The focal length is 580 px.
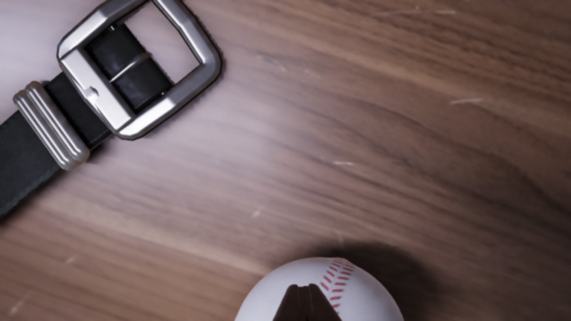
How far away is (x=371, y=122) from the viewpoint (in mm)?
255

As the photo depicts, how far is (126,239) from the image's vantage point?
265 millimetres

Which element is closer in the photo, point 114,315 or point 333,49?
point 333,49

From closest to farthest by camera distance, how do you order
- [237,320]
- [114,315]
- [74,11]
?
[237,320]
[74,11]
[114,315]

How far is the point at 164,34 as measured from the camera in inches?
9.83

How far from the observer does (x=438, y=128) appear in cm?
25.5

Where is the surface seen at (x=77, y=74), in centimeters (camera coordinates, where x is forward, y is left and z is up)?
(24.1, 8.6, 3.6)

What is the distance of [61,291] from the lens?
0.886ft

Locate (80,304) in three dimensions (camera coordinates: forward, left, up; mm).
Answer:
(271, 95, -67)

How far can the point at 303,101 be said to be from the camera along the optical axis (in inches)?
9.99

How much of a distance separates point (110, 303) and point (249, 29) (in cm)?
14.1

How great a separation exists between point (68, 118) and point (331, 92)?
0.113 metres

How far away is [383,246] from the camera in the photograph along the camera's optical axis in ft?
0.868

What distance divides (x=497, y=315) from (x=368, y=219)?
0.250 feet

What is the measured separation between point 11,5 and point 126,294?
0.137m

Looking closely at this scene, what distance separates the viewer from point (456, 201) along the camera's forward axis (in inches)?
10.26

